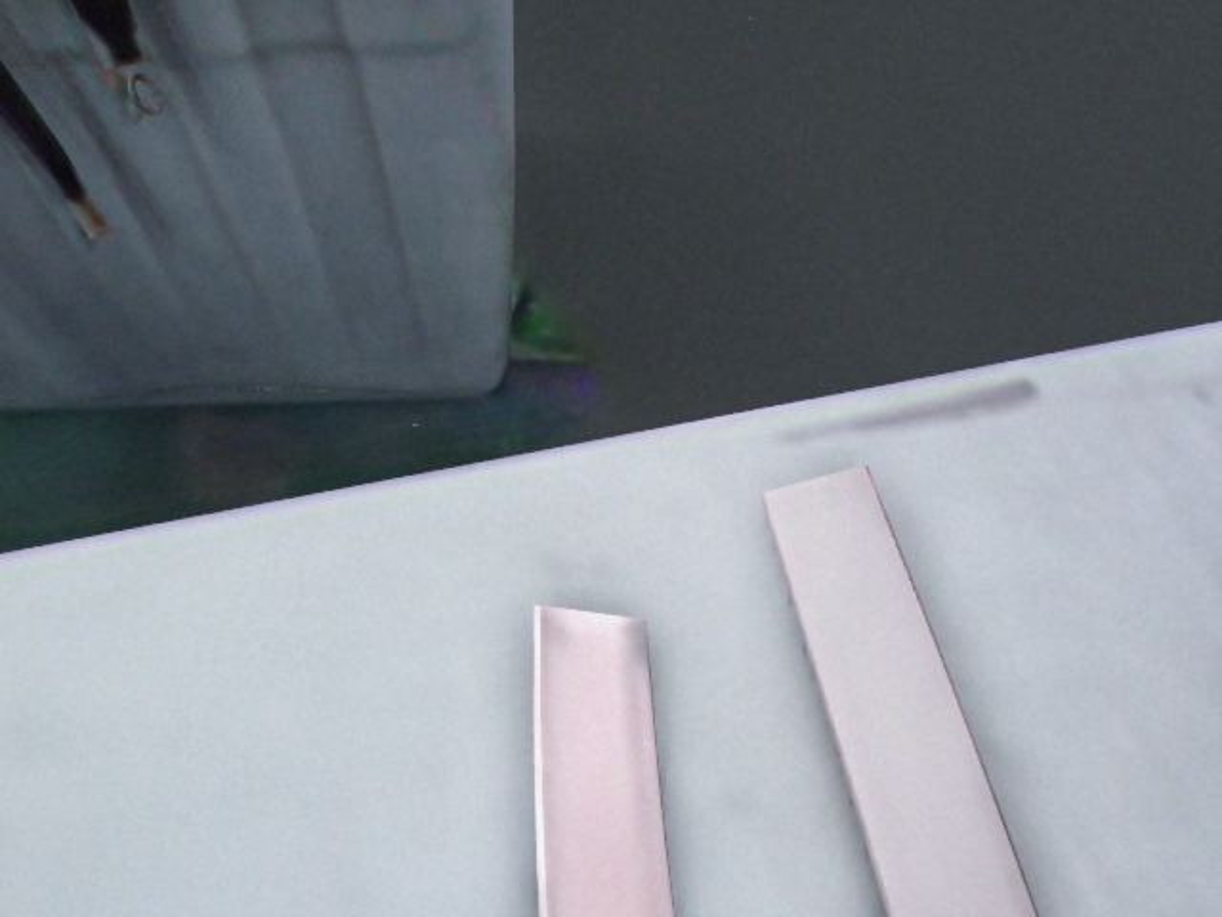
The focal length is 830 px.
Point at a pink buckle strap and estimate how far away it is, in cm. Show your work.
Pixel: (842, 574)
Edge pixels: (830, 727), (954, 686)
Span in the image = √((954 - 830)² + (727 - 686)²) = 131 px
Actual span ≈ 1.9 cm
Depth = focal length · actual span / span in the image = 830 · 1.9 / 131 = 12.0 cm
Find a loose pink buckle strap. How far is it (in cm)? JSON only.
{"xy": [587, 786], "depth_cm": 11.3}
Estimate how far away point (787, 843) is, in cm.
11.8
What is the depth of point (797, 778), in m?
0.12
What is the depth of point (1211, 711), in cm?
13.1
